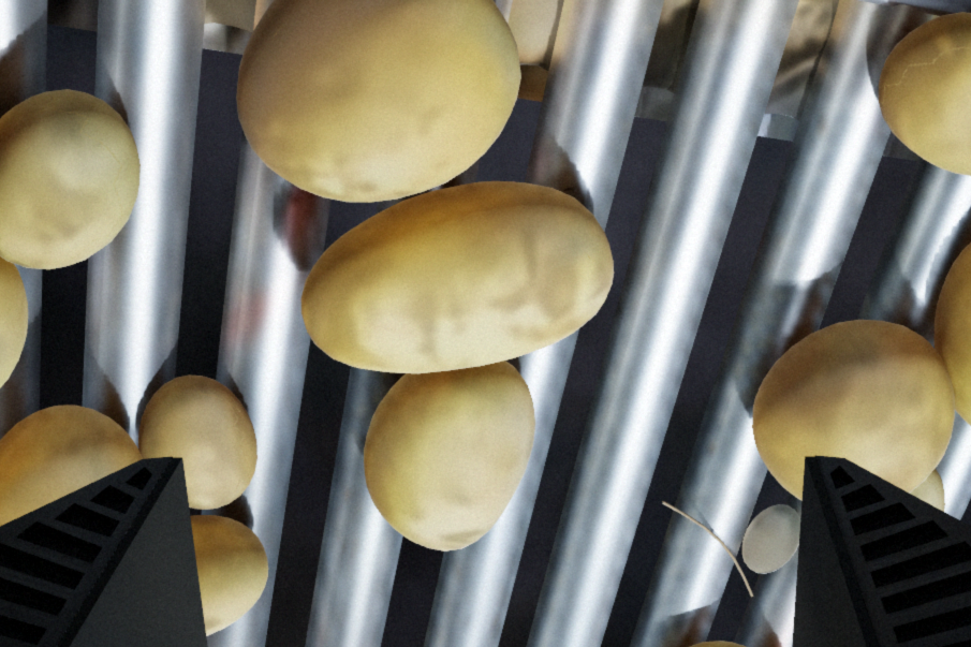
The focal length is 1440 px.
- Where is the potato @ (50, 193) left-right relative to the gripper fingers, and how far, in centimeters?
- It comes to 9.4 centimeters left.
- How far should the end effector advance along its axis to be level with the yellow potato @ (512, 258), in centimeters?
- Approx. 13.7 centimeters.
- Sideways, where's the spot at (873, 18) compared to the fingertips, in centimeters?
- Should be 7.2 centimeters right.
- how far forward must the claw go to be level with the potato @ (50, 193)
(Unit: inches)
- That'd be 4.8 inches.
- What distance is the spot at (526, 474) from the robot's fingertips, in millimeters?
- Something like 198 millimeters.
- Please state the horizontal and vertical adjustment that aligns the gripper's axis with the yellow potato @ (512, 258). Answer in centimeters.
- Go 0.6 centimeters left and 1.0 centimeters down.
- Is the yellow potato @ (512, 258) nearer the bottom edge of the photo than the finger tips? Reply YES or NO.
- NO.
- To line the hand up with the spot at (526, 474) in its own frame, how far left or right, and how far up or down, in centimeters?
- You'd move 0.6 centimeters left and 8.2 centimeters down.
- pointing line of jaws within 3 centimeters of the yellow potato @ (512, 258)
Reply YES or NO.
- YES
